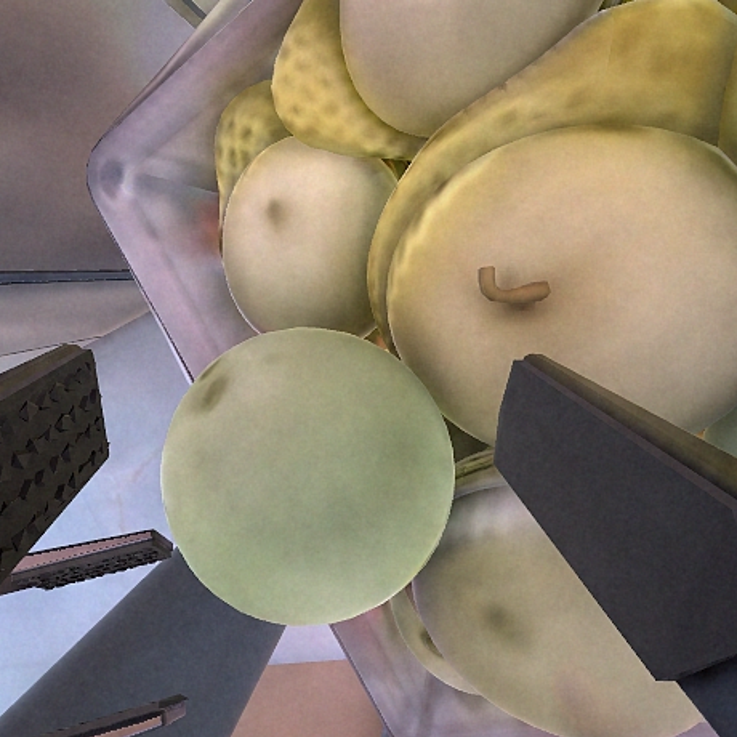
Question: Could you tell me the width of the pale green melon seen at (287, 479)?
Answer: Around 8.6 centimeters

